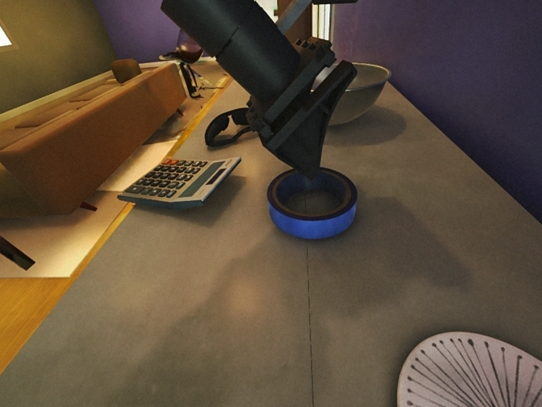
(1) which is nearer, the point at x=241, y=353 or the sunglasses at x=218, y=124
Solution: the point at x=241, y=353
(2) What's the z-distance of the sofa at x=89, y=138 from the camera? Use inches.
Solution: about 62.4 in
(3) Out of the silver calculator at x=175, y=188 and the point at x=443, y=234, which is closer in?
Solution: the point at x=443, y=234
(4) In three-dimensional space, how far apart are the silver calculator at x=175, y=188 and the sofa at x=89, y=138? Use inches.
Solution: about 66.8 in
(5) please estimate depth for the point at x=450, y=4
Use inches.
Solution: about 15.1 in
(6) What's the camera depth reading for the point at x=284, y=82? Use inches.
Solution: about 8.4 in
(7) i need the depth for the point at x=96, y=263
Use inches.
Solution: about 9.8 in
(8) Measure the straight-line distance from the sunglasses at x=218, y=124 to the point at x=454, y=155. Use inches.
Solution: about 14.9 in
